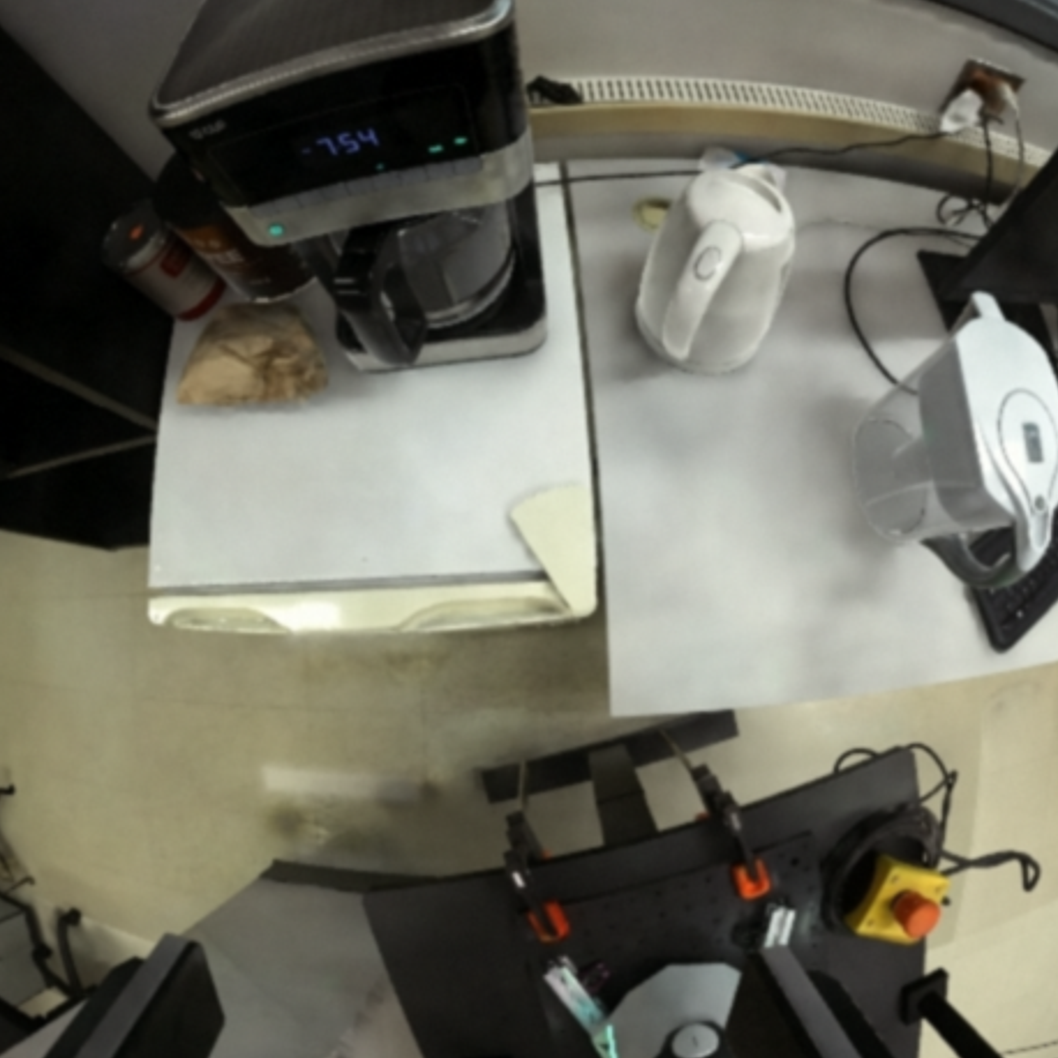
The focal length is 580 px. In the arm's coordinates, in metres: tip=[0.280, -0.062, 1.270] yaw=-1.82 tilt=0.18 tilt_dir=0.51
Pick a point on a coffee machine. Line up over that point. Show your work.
Coffee machine: at (361, 118)
Spot straight below the gripper: (563, 647)
Offset right in the picture ≈ -0.079 m
Offset up in the picture ≈ 0.312 m
Picture right, in the arm's axes = (cos(yaw), sin(yaw)) = (cos(-1.82), sin(-1.82)) = (-0.247, -0.969)
Picture up, in the arm's axes = (-sin(yaw), cos(yaw)) = (0.969, -0.247)
Move = offset right · picture right + offset up · picture up = -0.079 · (-0.247, -0.969) + 0.312 · (0.969, -0.247) = (0.322, -0.001) m
Target = tip + move = (0.280, -0.062) + (0.322, -0.001) = (0.602, -0.063) m
Length of the move = √(0.322² + (-0.001)²) = 0.322 m
Lined up before moving (within 0.02 m)? 0.322 ≥ 0.02, so no
